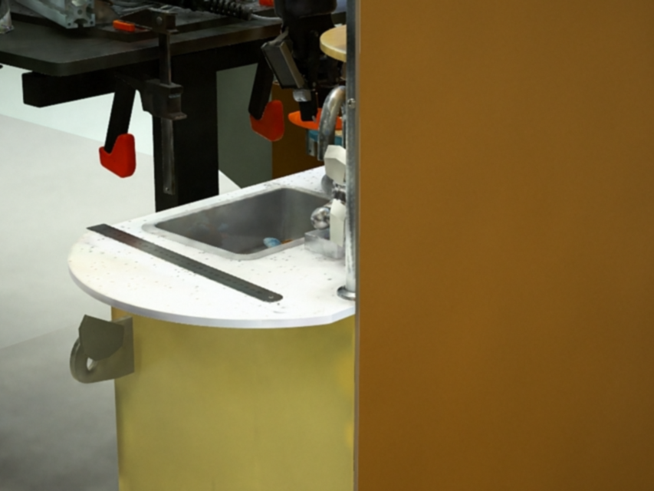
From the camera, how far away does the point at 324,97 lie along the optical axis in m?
1.869

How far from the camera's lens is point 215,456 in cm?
179.6

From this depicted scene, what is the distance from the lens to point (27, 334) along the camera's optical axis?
3.032m

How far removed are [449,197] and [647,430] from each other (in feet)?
1.995

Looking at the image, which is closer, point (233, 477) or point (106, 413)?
point (233, 477)

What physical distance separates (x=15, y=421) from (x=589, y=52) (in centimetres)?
130.8

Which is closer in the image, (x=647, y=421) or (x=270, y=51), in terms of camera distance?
(x=270, y=51)

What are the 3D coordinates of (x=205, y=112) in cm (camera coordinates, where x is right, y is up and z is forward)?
(-16.7, 18.3, 215.4)

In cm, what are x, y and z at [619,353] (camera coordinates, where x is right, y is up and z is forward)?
(37.3, -13.7, 198.4)

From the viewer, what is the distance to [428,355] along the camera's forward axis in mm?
1681

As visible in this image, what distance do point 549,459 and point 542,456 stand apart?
19mm

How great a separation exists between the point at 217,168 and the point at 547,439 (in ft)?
2.034

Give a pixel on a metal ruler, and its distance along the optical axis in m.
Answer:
(103, 230), 1.803 m

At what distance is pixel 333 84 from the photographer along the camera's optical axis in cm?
186.7

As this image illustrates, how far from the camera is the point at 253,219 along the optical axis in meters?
1.942

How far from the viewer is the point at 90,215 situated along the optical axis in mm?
3763

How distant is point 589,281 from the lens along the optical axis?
189.1 centimetres

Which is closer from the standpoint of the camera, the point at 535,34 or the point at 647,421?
the point at 535,34
